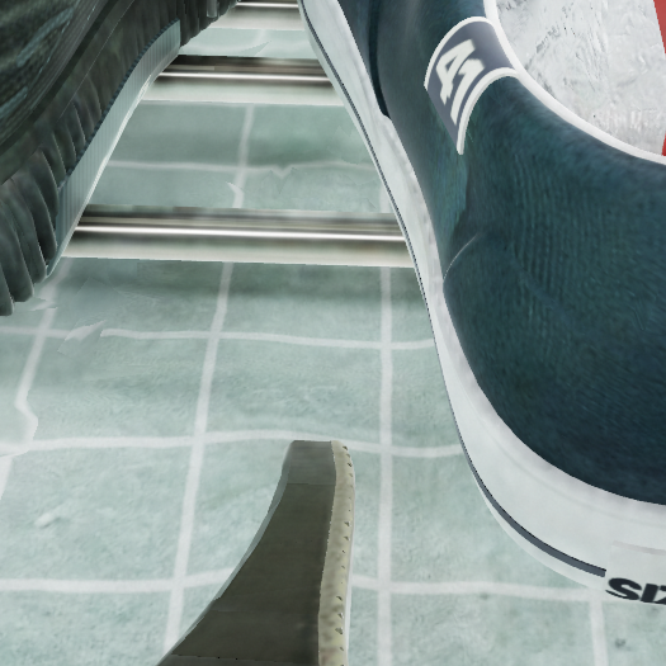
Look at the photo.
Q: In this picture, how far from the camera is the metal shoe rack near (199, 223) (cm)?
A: 23.0
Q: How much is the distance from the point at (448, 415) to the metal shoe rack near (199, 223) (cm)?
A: 9.0
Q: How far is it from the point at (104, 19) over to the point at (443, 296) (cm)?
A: 10.1
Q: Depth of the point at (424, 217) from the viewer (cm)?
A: 19.0
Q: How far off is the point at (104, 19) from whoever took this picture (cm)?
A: 22.6
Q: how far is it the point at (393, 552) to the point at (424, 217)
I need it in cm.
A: 9.6
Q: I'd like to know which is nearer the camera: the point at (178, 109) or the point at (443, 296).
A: point at (443, 296)
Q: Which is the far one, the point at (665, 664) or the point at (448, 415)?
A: point at (448, 415)
